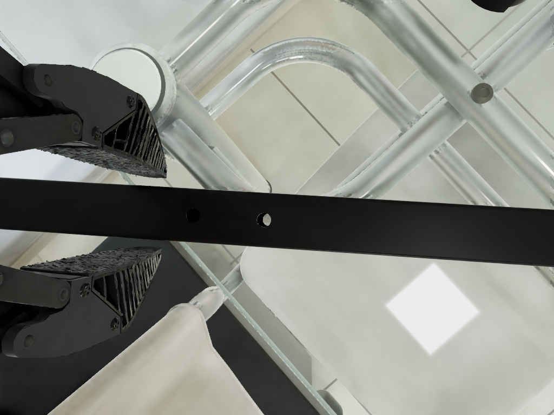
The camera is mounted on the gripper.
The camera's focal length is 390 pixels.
Question: What distance is there between the surface at (68, 128) and the black metal bar at pixel (149, 218)?
Answer: approx. 7.4 cm

Question: closer to camera: the surface at (68, 128) or the black metal bar at pixel (149, 218)?
Answer: the surface at (68, 128)

Question: Estimate the camera's range to the surface at (73, 368).
Answer: approx. 69.2 cm

Question: Depth of the surface at (279, 203) from the viewer?
Answer: approx. 17.9 cm

Question: How far back from the lens is the surface at (47, 150)?
Answer: approx. 13.9 cm

